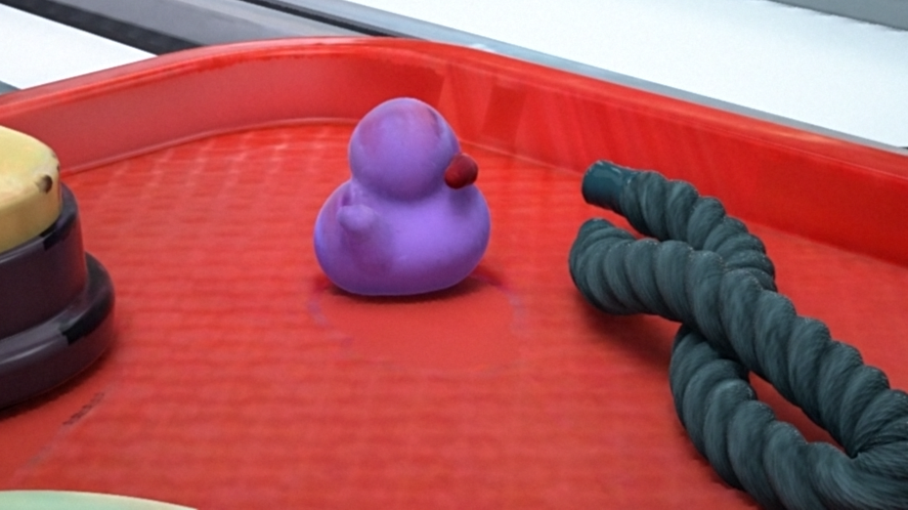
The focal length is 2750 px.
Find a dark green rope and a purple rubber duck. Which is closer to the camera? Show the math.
Dark green rope: at (710, 356), depth ≈ 43.9 cm
Purple rubber duck: at (367, 231), depth ≈ 49.1 cm
Depths: 43.9 < 49.1
Closer: dark green rope
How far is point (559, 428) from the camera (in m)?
0.442
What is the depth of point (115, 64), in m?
0.689
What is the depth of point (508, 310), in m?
0.494
